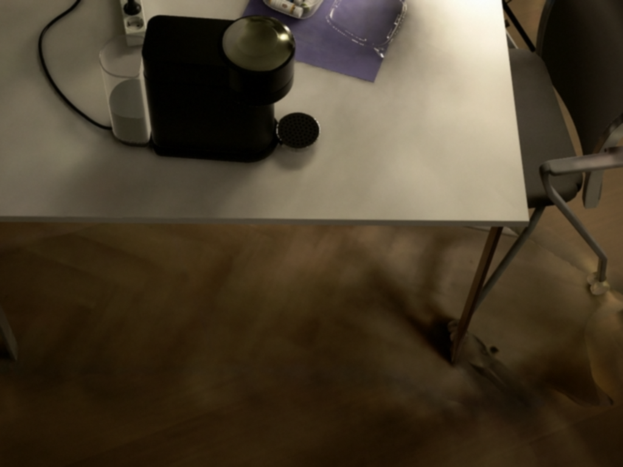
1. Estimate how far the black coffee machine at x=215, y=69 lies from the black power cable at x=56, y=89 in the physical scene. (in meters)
0.47 meters
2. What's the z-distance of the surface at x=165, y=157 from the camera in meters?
2.35 meters
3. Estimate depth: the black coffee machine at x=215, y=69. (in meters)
2.11 meters
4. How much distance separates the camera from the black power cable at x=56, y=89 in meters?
2.42 meters
